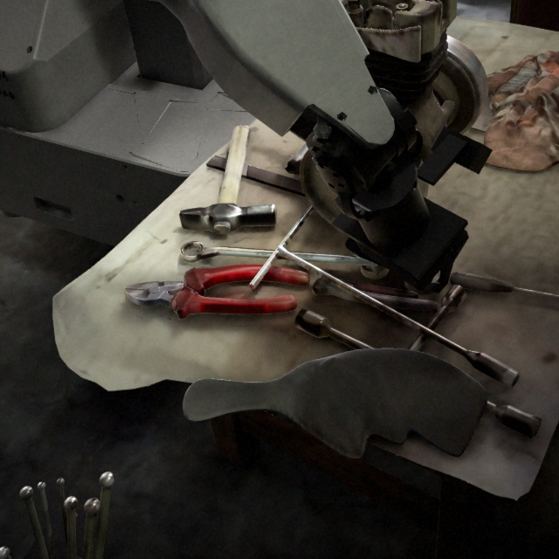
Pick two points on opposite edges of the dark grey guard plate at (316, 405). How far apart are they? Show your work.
Physical size ≈ 26.1 cm
Edges: (183, 410), (487, 400)
Apparent size = √((487 − 183)² + (410 − 400)²) = 304 px
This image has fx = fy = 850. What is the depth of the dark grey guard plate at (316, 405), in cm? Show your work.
Depth = focal length × physical size / apparent size = 850 × 26.1 / 304 = 73.0 cm
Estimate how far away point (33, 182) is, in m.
1.331
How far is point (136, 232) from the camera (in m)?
0.963
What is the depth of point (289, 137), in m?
1.043
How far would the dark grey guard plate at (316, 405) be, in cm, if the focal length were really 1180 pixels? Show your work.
Depth = focal length × physical size / apparent size = 1180 × 26.1 / 304 = 101.3 cm
